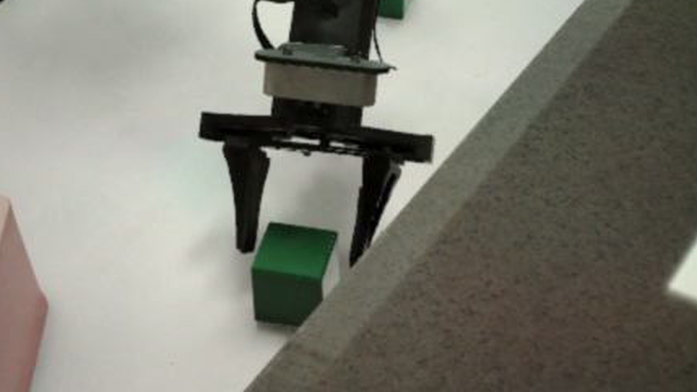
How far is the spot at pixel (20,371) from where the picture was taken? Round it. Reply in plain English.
It's roughly 37 inches from the lens.

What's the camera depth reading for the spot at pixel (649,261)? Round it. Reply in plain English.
Approximately 36 inches.

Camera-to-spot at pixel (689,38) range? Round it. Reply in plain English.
The depth is 42 inches.

